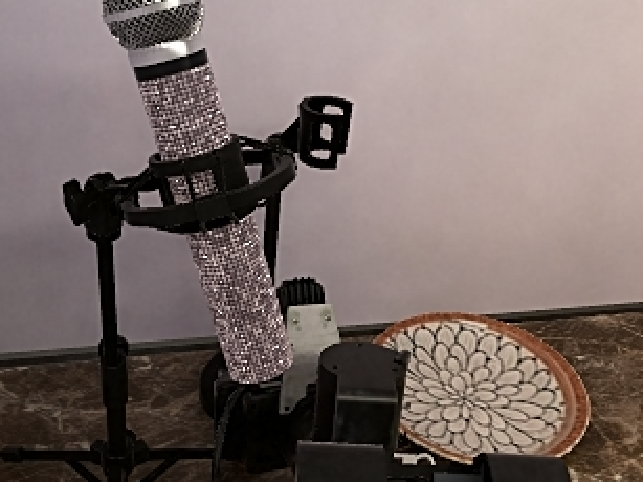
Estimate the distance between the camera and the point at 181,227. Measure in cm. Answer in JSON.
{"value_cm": 41.4}
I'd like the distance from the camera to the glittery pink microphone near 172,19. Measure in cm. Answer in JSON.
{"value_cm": 37.8}
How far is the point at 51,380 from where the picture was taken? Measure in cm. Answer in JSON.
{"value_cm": 74.4}
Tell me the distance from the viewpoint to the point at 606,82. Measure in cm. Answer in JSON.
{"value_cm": 79.1}
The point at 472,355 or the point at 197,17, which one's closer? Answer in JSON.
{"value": "point at 197,17"}
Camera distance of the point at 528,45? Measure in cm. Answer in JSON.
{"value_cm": 74.7}
